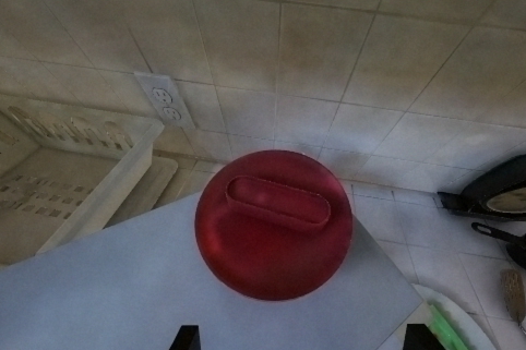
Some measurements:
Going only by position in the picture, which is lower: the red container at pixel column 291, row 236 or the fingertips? the fingertips
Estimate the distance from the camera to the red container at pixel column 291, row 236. 116 millimetres
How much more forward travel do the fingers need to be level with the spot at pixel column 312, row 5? 157 millimetres
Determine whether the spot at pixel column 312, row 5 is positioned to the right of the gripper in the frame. yes
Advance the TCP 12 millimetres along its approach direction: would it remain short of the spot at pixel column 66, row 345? yes
